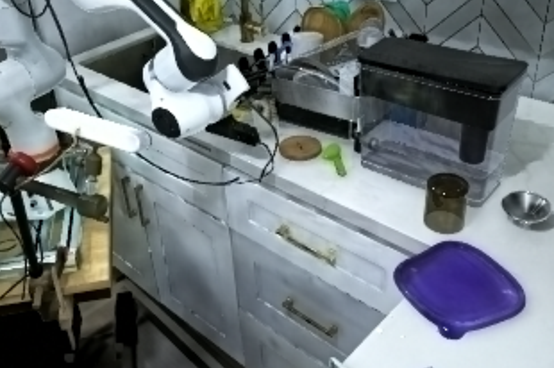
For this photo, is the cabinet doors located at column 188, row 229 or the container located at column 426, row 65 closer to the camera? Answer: the container
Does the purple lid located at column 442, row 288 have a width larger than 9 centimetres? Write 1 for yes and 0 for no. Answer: 1
